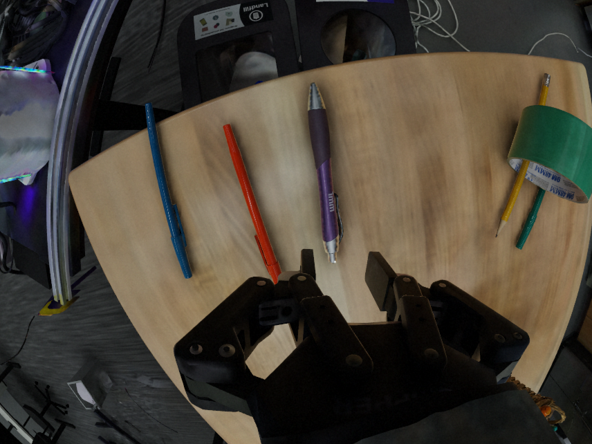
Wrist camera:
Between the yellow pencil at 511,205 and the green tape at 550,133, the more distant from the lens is the yellow pencil.
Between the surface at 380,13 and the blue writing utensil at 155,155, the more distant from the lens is the surface at 380,13.
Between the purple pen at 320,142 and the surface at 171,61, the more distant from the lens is the surface at 171,61.
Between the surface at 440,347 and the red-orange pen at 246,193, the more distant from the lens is the red-orange pen at 246,193.
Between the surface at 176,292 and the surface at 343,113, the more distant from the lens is the surface at 176,292.
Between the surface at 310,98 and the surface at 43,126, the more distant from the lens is the surface at 43,126.
